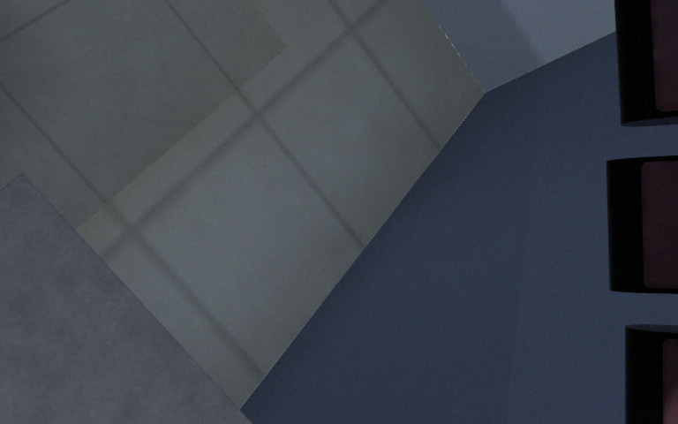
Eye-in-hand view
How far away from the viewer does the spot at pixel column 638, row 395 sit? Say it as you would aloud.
one hundred forty-three millimetres

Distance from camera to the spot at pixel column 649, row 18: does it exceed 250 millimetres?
no

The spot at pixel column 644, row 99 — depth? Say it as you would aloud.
one hundred forty-two millimetres

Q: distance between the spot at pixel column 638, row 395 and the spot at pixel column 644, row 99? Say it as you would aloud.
fifty-five millimetres

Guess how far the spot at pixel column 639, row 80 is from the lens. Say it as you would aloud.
one hundred forty-three millimetres

